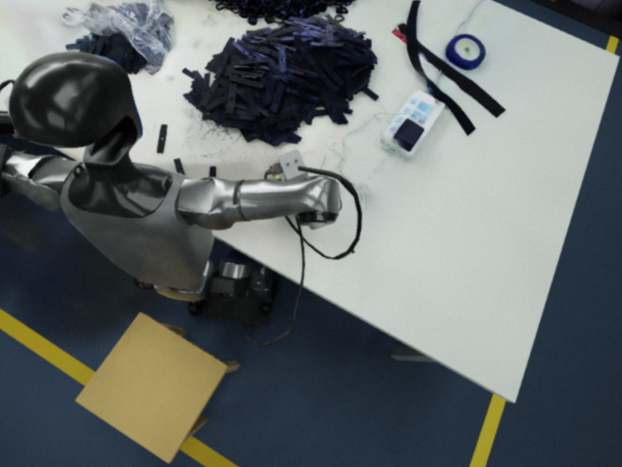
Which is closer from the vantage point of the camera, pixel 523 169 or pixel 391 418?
pixel 523 169

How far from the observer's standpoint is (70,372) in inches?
55.50

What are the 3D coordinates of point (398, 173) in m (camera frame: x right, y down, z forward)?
(0.249, -0.170, 0.955)

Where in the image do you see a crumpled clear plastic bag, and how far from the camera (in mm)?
(139,29), 958 mm

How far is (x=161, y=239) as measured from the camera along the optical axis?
54.9cm

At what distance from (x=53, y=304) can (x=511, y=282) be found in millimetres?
1796

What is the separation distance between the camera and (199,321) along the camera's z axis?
4.973ft

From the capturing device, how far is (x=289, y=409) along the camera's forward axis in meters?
1.421

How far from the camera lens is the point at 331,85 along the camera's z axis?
1002 millimetres

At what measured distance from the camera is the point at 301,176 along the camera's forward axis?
731mm

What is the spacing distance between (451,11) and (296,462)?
1808mm

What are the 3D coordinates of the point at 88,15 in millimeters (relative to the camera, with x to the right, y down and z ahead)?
(-614, -602, 932)

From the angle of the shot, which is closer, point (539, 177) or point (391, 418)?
point (539, 177)

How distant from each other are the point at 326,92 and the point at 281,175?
0.311 m

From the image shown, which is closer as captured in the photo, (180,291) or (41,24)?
(180,291)

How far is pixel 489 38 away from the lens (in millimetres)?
1162

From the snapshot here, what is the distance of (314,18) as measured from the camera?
107.2cm

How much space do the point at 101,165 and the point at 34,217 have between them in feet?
5.082
